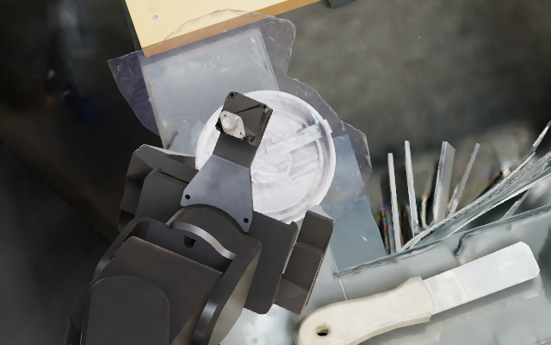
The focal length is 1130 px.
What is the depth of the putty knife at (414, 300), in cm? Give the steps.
Real size ~ 18.6 cm
Edges: (293, 340), (536, 261)
Size in pixels = sqrt((536 - 293)**2 + (340 - 261)**2) = 256 px
Depth = focal length * real size / size in pixels = 1130 * 18.6 / 256 = 82.1 cm
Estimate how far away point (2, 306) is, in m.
1.545
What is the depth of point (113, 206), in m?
1.831
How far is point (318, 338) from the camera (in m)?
0.803
